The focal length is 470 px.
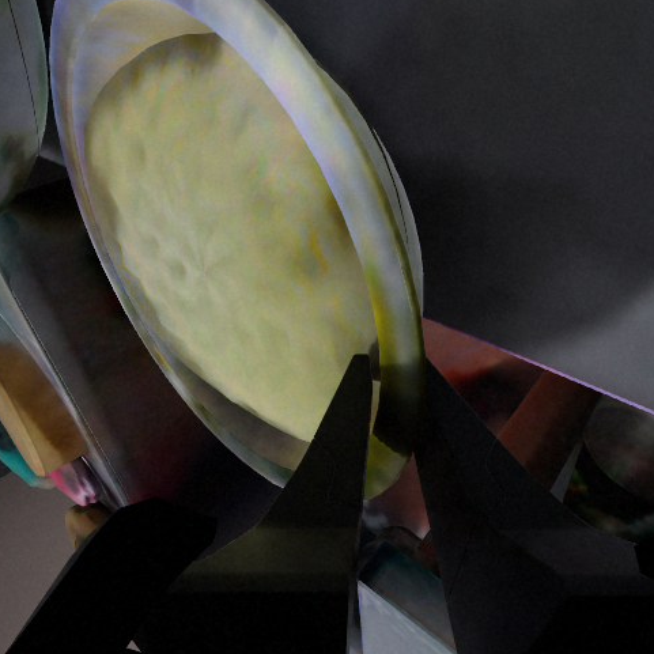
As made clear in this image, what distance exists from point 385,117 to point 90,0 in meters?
0.091

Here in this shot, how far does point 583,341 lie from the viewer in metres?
0.155

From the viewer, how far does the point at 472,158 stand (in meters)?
0.150

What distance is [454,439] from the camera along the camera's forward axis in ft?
0.305

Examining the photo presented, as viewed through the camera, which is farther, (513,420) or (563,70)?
(513,420)

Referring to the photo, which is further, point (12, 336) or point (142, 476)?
point (142, 476)

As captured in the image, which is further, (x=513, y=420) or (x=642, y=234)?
(x=513, y=420)

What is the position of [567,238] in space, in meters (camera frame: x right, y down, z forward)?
(0.073, -0.027, 0.142)

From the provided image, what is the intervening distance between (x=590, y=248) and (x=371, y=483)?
0.094 meters

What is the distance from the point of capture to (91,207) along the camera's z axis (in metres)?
0.196

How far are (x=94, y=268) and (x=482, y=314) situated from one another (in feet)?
2.608

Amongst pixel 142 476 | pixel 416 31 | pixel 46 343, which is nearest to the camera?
pixel 416 31

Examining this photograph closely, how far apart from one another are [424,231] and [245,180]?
0.072 meters

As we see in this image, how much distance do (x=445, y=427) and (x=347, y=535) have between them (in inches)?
1.38

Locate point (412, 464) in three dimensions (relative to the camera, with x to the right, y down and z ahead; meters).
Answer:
(0.307, 0.492, 1.680)

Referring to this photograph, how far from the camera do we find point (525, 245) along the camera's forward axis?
15.2cm

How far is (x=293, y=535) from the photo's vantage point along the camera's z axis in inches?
2.78

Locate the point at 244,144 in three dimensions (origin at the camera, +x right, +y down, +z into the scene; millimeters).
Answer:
(-24, -52, 136)

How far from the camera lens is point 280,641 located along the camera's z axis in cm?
6.3

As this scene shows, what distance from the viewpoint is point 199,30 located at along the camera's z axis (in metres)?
0.138

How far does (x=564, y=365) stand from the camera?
16.4 centimetres

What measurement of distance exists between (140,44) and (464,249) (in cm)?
12.4

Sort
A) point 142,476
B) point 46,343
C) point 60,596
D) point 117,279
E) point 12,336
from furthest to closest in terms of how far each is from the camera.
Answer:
point 142,476, point 12,336, point 46,343, point 117,279, point 60,596
